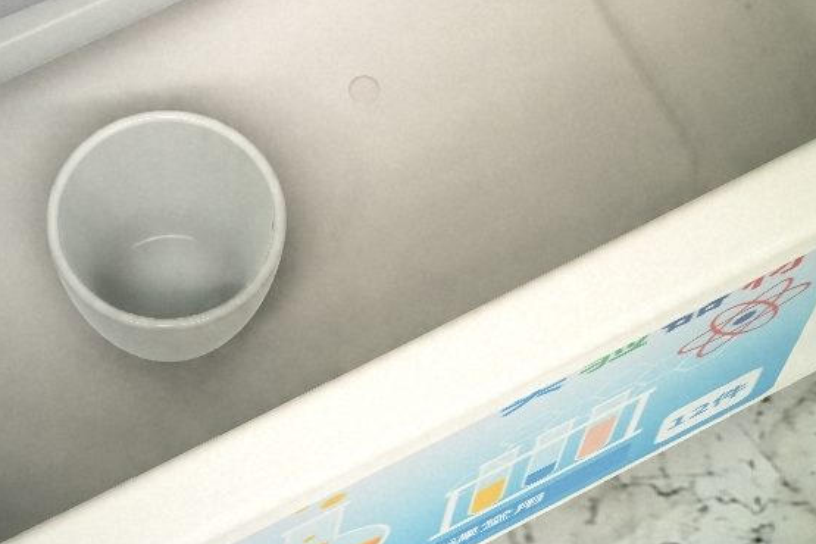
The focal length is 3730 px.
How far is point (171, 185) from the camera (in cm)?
71.5
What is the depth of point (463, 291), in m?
0.724
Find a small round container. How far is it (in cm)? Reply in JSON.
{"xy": [181, 218], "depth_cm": 72.2}
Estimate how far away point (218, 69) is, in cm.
74.0
